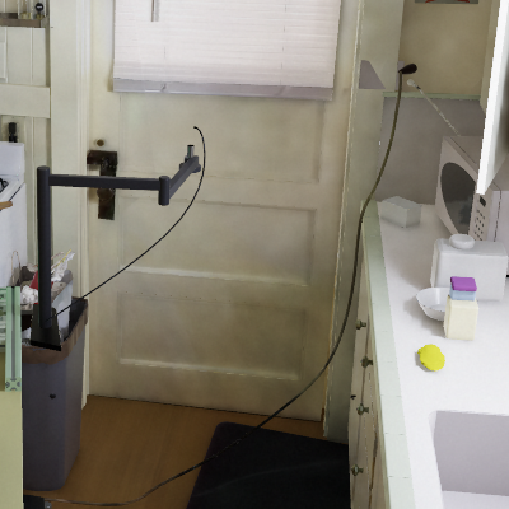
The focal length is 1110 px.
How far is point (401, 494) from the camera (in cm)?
202.9
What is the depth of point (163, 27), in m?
3.484
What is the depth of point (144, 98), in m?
3.615
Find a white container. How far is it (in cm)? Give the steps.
Location: (485, 274)
Edge pixels: (432, 261), (506, 271)
Apparent size = √((506 - 432)² + (271 - 261)²) = 75 px
Real size ≈ 17.6 cm
Depth = focal length · real size / apparent size = 1110 · 17.6 / 75 = 260.5 cm
